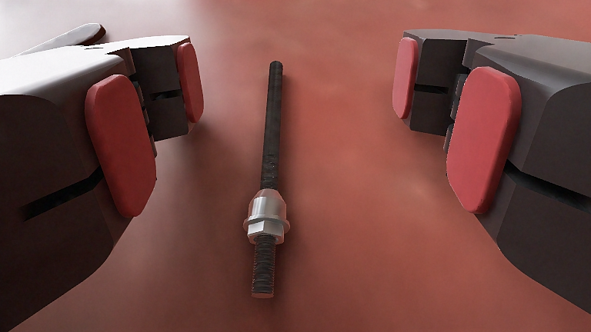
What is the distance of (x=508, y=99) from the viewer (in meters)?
0.06

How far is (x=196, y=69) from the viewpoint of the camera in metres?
0.15

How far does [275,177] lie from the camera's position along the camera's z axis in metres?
0.14

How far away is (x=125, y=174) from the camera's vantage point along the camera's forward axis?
7.4cm

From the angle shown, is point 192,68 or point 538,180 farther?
point 192,68

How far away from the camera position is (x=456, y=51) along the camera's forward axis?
114mm

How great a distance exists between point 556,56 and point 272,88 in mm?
132

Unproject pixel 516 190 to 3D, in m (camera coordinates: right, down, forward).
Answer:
(0.045, 0.005, 0.062)

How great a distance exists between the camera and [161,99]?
12.6 centimetres

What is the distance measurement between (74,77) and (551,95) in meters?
0.09

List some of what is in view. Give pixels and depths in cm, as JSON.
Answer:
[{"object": "dark axle rod", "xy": [267, 209], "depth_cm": 12.7}]

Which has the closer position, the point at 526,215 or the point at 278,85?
the point at 526,215

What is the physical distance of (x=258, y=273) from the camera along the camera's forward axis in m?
0.12

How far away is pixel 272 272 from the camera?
117mm

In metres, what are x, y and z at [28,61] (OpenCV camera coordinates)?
(-0.070, -0.027, 0.080)

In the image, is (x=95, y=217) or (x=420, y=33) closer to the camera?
(x=95, y=217)

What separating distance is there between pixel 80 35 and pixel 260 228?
0.20m
